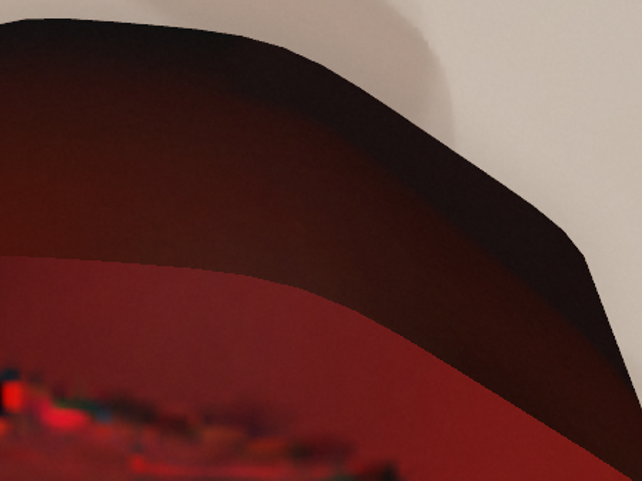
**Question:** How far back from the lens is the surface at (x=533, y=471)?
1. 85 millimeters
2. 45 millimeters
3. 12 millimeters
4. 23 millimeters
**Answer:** 1.

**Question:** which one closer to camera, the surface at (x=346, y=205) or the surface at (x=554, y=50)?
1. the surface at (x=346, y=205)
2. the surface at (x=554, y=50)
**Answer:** 1.

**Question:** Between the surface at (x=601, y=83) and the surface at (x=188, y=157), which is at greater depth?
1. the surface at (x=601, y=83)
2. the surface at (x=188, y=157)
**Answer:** 1.

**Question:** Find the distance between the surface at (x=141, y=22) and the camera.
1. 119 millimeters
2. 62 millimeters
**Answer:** 1.

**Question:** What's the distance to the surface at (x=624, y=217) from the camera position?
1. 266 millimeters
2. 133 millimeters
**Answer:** 2.

